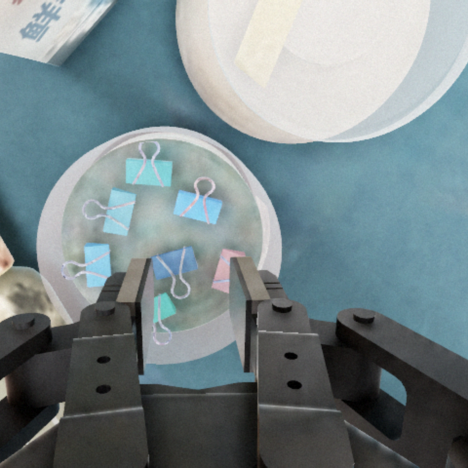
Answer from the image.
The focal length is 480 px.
Operator: right shift needed to reach pixel (61, 57)? Reply YES or NO.
Robot: NO
Operator: I need to line up with the binder clip located at (194, 210). How far sideways?
Robot: 0.2 cm to the right
Operator: Approach-axis distance from fingertips to the binder clip located at (194, 210), please.
Robot: 5.3 cm
Operator: How far is pixel (59, 318) laterally from where the fingertips are?
Robot: 6.5 cm to the left
Operator: Is pixel (167, 260) left or right of the gripper, and by how much?
Robot: 1.0 cm to the left
Operator: Looking through the gripper camera, what's the vertical distance between the gripper's aim line and the binder clip located at (194, 210)?
Robot: 1.4 cm up
Operator: I'd like to know the vertical offset, gripper frame, from my fingers' line to pixel (61, 57).
Robot: 7.8 cm up
